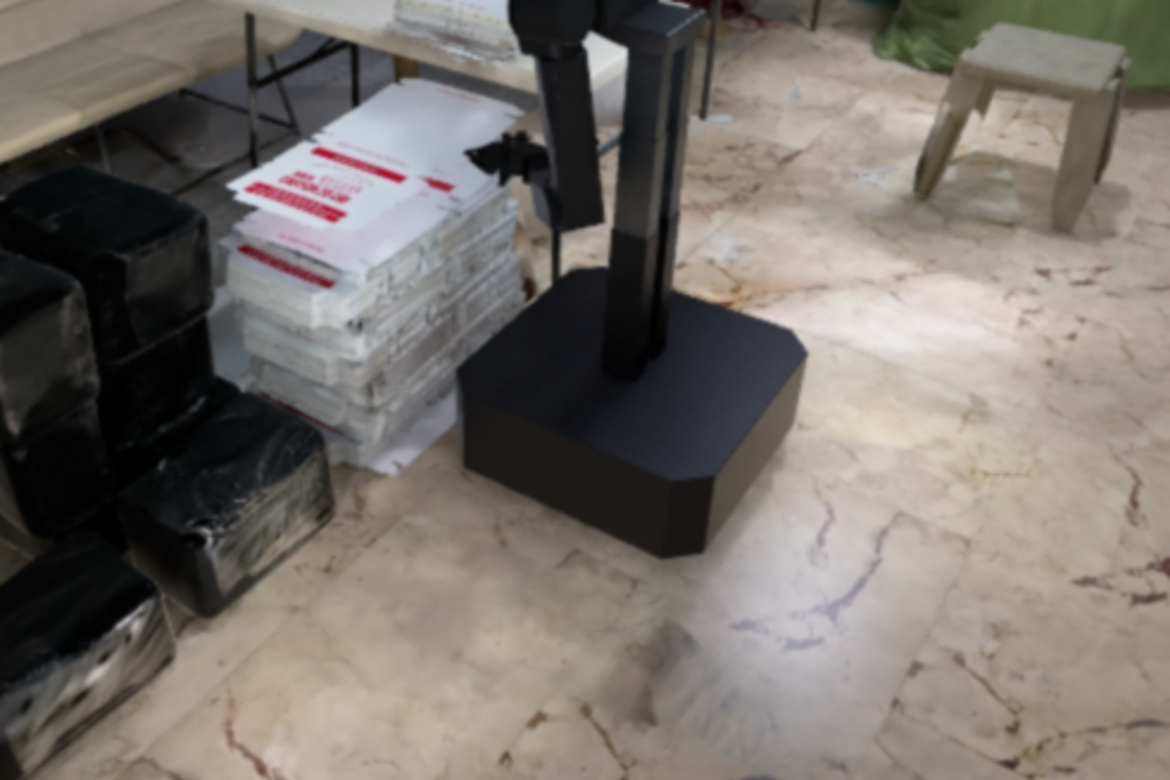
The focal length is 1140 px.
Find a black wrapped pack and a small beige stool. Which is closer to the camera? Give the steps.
Black wrapped pack: at (219, 476), depth: about 220.1 cm
Small beige stool: at (1087, 151), depth: about 326.8 cm
Compare the depths: 220.1 < 326.8
Closer to the camera: black wrapped pack
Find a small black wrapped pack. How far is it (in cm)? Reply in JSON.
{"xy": [15, 638], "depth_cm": 188.5}
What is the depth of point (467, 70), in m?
2.645
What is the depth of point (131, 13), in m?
3.762
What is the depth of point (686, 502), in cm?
218.6
